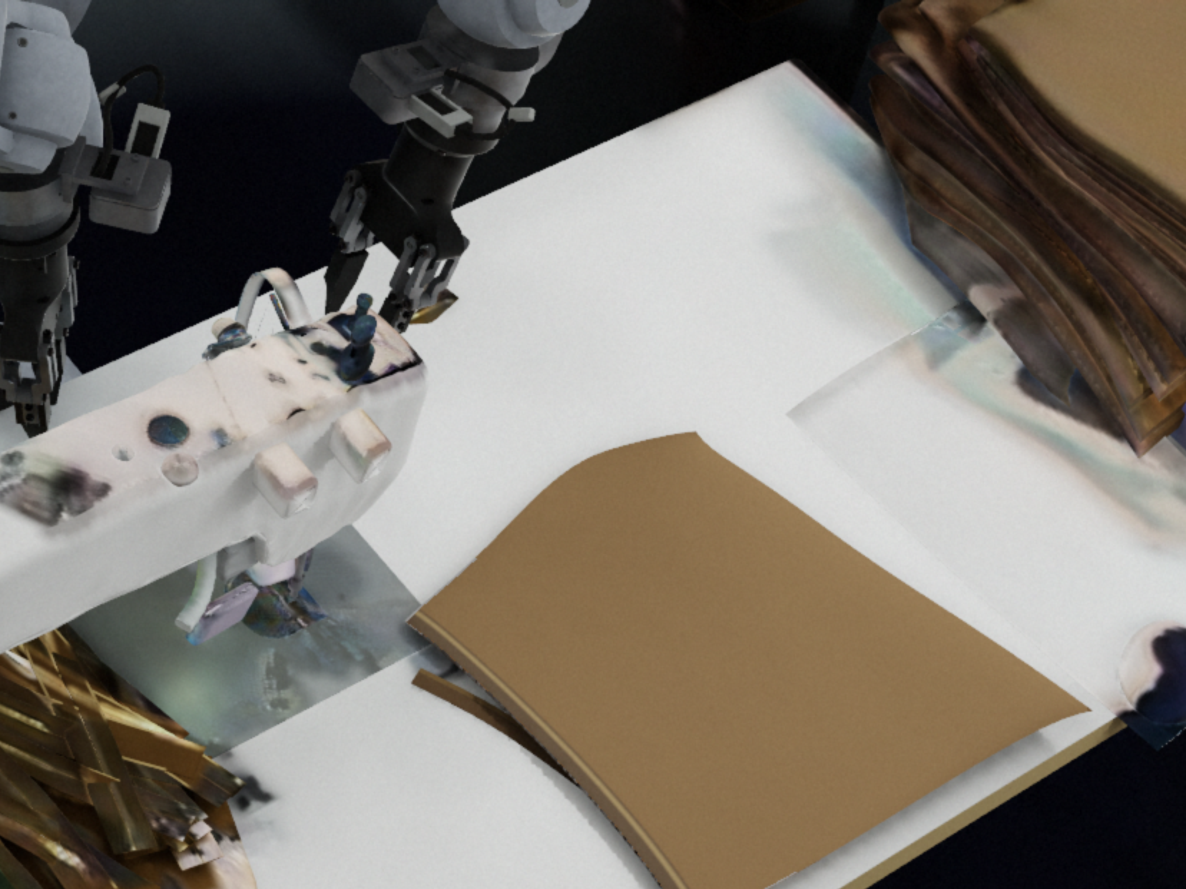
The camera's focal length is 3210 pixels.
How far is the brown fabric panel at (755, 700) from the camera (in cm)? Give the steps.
True size ~ 32.8 cm
Opposite edges: (532, 500), (887, 818)
Apparent size = sqrt((887 - 532)**2 + (818 - 500)**2) = 477 px
Depth = focal length * true size / apparent size = 3210 * 32.8 / 477 = 220.7 cm
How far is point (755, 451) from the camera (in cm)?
226.4
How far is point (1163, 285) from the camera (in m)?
2.264
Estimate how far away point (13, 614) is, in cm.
183.5
